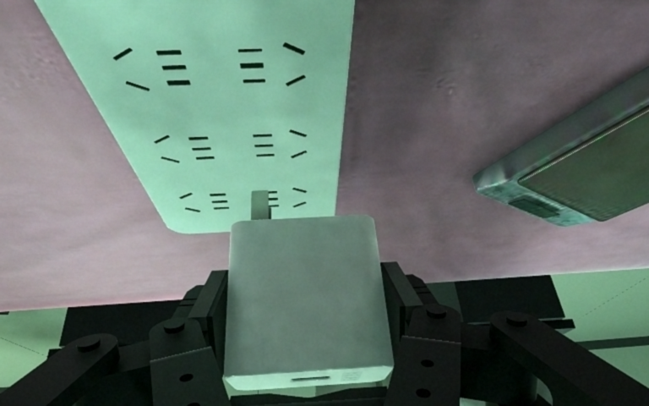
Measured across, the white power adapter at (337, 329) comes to 5 cm.
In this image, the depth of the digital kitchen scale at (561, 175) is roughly 24 cm.
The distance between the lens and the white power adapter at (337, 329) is 13 cm.
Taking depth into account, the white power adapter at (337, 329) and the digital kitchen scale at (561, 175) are 18 cm apart.
